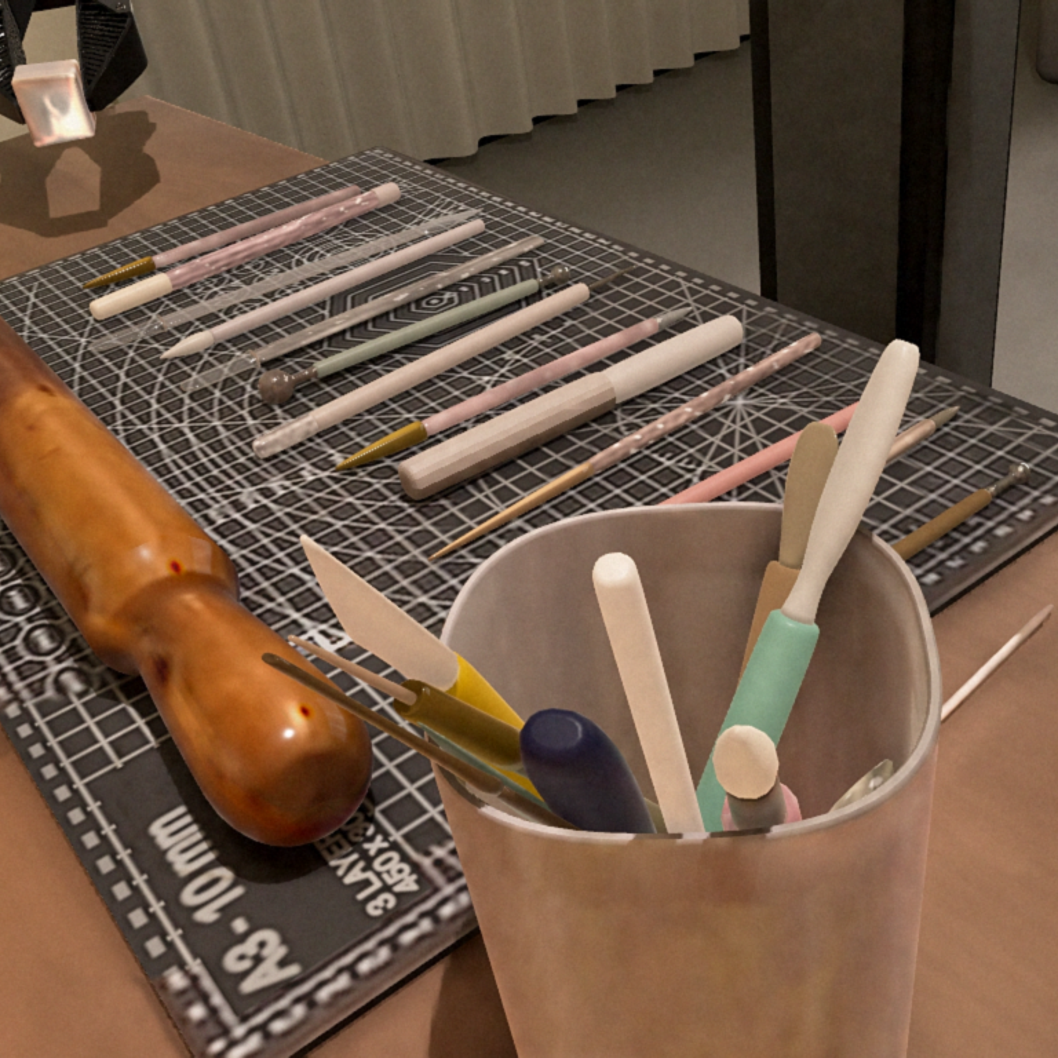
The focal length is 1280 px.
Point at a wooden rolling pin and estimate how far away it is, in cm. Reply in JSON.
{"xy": [197, 639], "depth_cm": 30.0}
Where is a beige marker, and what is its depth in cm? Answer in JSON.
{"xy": [580, 396], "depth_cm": 42.1}
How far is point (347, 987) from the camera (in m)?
0.26
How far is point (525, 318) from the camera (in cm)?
48.5
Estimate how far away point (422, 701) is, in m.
0.16
